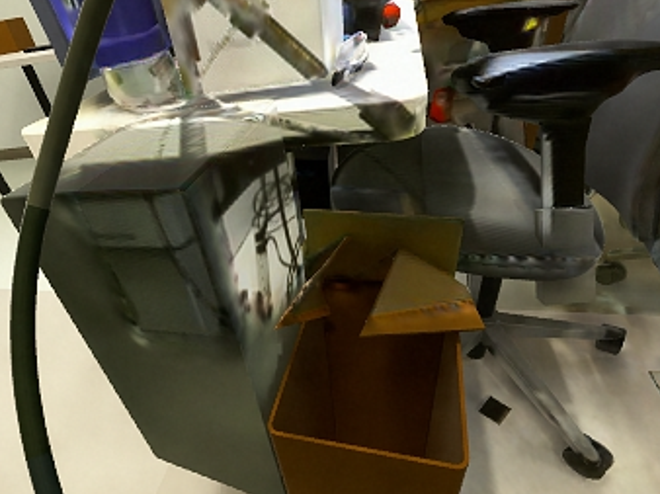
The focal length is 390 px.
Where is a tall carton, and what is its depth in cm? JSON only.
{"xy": [358, 457], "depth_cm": 37.5}
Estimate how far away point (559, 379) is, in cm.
96.9
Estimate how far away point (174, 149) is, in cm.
34.1
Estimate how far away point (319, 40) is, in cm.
56.1
